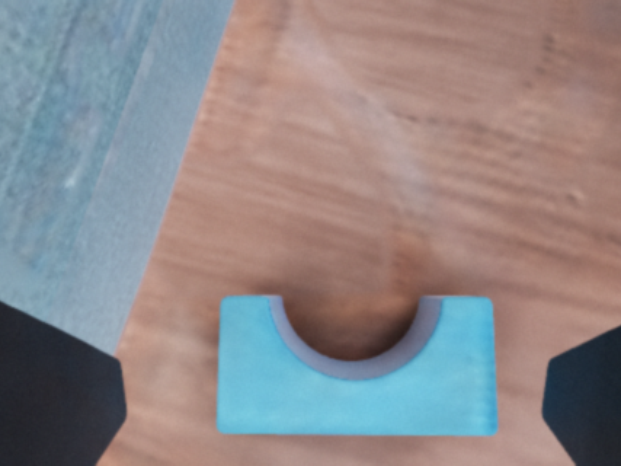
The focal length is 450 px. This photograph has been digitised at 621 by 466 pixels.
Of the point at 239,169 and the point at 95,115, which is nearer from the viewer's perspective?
the point at 239,169

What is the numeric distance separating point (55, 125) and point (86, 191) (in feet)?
0.133

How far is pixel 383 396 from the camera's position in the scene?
99 millimetres

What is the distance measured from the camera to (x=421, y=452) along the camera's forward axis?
0.125 m

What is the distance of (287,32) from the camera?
0.470ft

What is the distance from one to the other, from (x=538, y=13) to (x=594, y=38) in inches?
0.74

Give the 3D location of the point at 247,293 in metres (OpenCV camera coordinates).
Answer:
(-0.018, 0.018, 0.133)

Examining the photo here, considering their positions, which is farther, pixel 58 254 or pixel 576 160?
pixel 58 254

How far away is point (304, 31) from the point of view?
5.63 inches

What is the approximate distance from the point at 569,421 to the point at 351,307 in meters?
0.068

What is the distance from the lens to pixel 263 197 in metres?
0.137

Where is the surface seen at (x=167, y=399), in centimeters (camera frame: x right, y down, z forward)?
(-4.1, 4.8, 13.1)

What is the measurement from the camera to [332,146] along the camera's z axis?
13.8 cm

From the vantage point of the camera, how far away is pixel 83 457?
68mm

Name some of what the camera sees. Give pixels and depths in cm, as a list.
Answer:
- blue arch block (423, 391): 9.9 cm

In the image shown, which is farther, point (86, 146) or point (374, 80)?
point (86, 146)

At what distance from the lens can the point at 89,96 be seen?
21.9cm

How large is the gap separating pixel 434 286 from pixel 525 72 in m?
0.073
